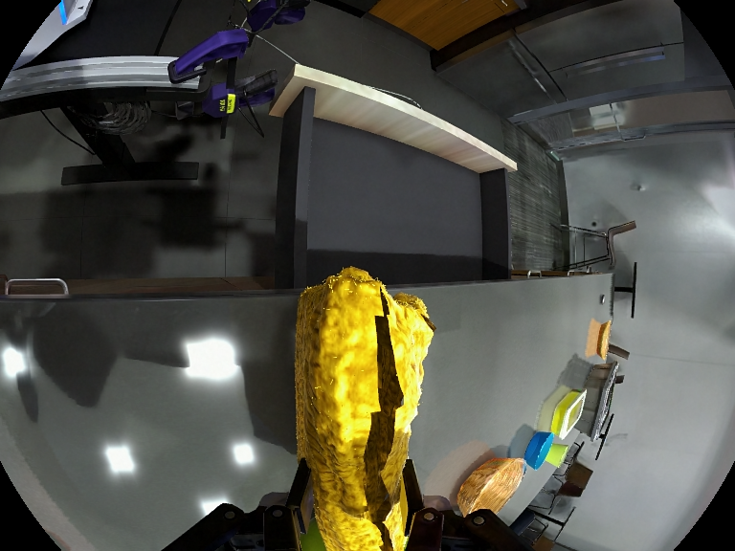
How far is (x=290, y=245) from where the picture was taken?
0.302 m

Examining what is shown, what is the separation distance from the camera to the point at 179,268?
89.9cm

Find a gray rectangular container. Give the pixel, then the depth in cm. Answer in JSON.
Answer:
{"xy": [593, 415], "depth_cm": 88.9}

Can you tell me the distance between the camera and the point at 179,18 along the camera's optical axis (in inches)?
7.87

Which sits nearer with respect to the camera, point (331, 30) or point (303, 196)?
point (303, 196)

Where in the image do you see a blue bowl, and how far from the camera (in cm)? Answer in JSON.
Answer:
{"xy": [537, 446], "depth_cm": 55.9}

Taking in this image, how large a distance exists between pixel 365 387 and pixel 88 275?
1.181 metres

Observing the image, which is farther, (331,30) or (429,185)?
(331,30)

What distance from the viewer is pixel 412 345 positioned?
0.366 feet

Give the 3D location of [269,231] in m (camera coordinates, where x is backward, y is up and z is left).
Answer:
(-1.099, 0.181, 0.399)

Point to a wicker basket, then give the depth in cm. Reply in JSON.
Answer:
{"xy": [474, 492], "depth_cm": 36.5}

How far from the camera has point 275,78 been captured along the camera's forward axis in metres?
0.301

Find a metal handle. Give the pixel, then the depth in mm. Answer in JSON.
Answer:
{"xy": [56, 282], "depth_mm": 168}

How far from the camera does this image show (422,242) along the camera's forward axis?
492 millimetres

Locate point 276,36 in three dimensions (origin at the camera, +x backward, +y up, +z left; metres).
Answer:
(-1.016, 1.198, 0.459)

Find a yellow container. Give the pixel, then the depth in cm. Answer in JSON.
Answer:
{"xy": [575, 398], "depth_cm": 71.5}

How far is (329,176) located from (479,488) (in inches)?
22.24

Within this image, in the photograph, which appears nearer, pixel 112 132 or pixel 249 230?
pixel 112 132

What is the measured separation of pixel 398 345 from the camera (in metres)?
0.100

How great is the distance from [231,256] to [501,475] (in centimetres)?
112.7

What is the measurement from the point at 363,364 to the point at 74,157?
131.9 cm

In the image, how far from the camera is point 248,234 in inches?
41.35
